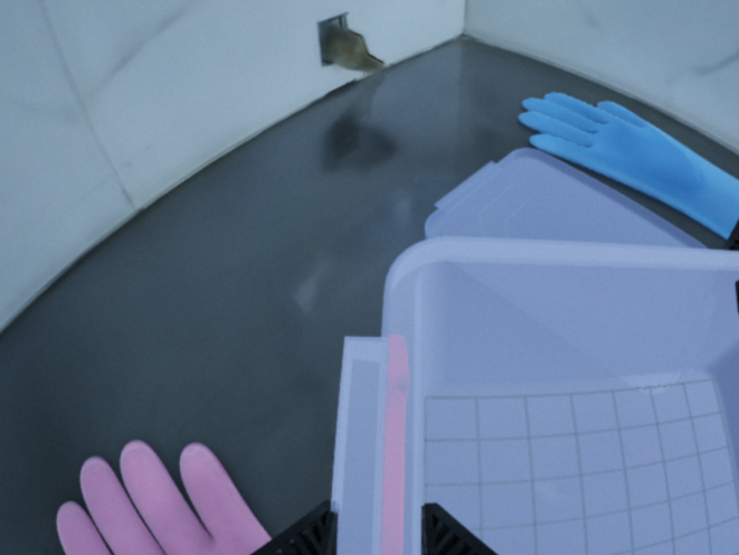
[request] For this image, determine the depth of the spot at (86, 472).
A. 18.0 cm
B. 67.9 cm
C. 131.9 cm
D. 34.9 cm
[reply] A
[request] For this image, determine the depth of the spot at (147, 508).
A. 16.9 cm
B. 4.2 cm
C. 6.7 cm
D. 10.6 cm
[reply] A
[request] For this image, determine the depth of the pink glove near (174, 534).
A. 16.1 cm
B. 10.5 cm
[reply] A
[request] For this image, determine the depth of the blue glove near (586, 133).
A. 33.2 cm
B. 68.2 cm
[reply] A
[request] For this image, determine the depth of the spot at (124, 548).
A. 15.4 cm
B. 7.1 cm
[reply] A
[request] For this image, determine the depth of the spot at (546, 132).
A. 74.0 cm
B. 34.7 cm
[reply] B
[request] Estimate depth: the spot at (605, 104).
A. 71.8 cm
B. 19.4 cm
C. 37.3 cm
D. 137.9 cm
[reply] C
